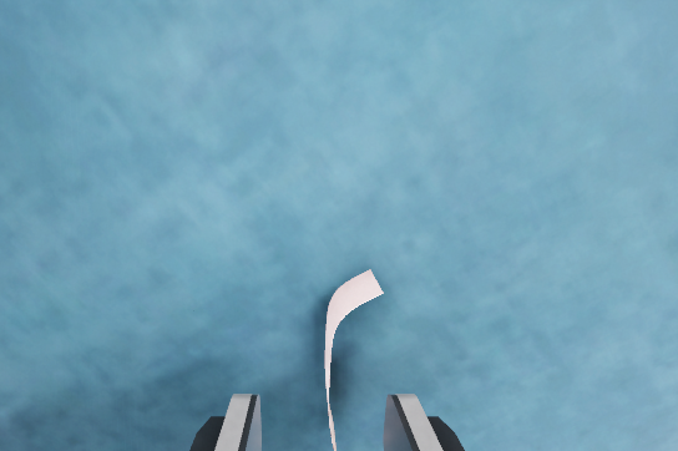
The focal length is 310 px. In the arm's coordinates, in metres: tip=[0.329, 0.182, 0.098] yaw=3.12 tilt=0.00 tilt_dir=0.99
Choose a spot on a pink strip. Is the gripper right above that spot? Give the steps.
Pink strip: at (357, 289)
Going straight down, the gripper lands at: (318, 354)
Offset right in the picture: about 0.011 m
Offset up in the picture: about 0.030 m
Picture right, in the arm's axes = (cos(yaw), sin(yaw)) = (cos(3.12), sin(3.12)) = (-1.000, 0.022)
Picture up, in the arm's axes = (-sin(yaw), cos(yaw)) = (-0.022, -1.000)
Move = offset right * picture right + offset up * picture up = 0.011 * (-1.000, 0.022) + 0.030 * (-0.022, -1.000) = (-0.012, -0.030) m
Goal = tip + move = (0.329, 0.182) + (-0.012, -0.030) = (0.317, 0.152) m
Length of the move = sqrt((-0.012)^2 + (-0.030)^2) = 0.032 m
Lined up (within 0.02 m)? 0.032 >= 0.02, so no
